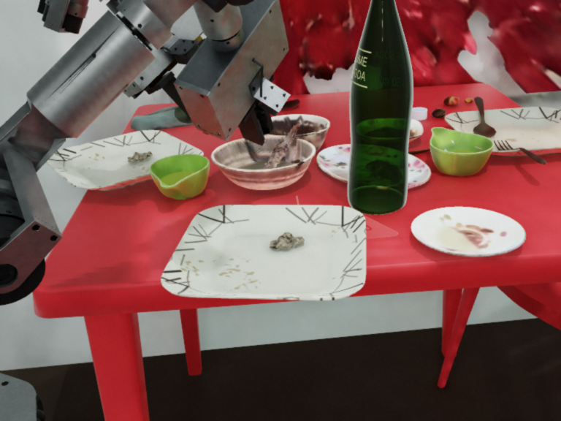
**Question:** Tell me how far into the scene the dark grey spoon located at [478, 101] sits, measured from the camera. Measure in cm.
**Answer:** 112.4 centimeters.

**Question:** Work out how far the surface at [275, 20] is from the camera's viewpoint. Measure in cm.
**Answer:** 67.1 centimeters.

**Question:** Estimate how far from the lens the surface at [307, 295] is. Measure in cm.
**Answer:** 61.3 centimeters.

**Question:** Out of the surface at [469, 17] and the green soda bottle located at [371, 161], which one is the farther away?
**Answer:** The surface at [469, 17].

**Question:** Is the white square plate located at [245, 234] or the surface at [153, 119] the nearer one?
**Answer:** The white square plate located at [245, 234].

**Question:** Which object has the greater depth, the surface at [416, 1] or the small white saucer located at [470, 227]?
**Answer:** The surface at [416, 1].

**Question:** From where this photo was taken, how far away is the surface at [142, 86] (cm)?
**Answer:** 73.2 centimeters.

